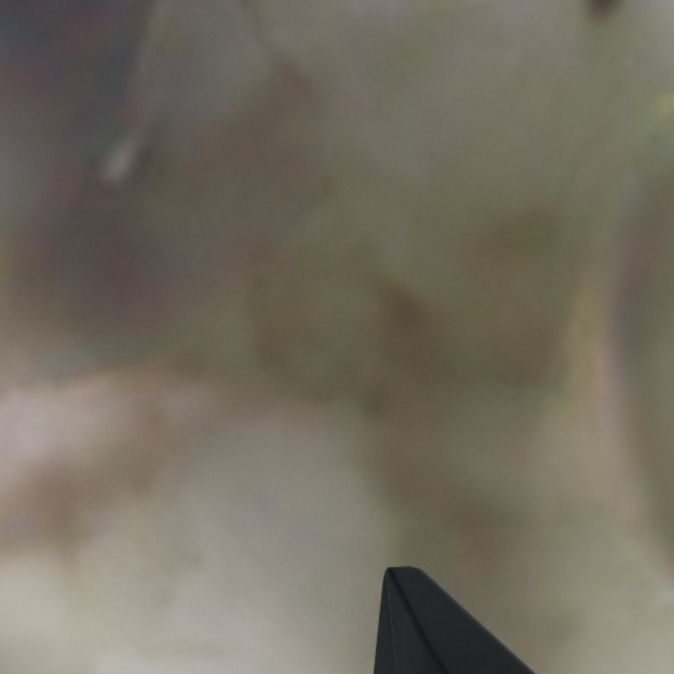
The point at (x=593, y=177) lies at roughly 21 cm from the camera.
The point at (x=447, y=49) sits 20 cm from the camera.
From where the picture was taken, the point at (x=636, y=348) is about 21 cm away.
